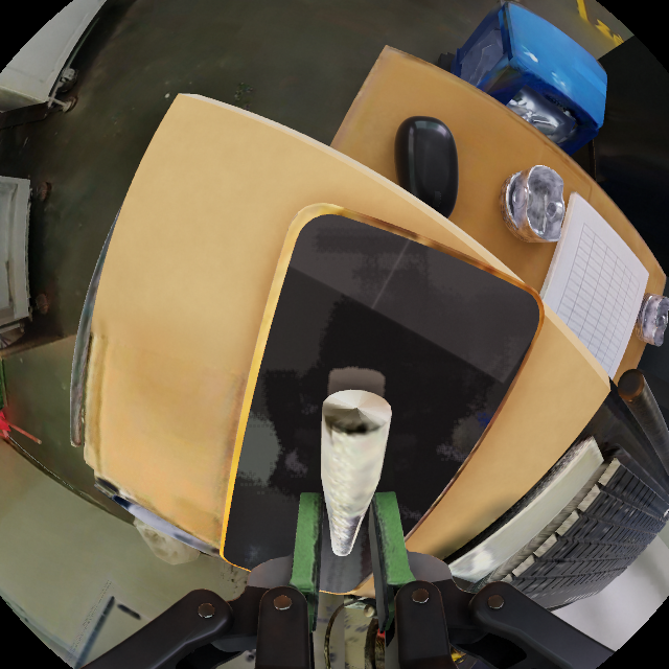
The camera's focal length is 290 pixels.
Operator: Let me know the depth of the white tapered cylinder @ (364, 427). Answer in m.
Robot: Approx. 0.066 m.
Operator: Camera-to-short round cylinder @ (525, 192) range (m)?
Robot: Approx. 0.216 m.
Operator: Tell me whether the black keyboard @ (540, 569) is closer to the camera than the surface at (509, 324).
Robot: No.
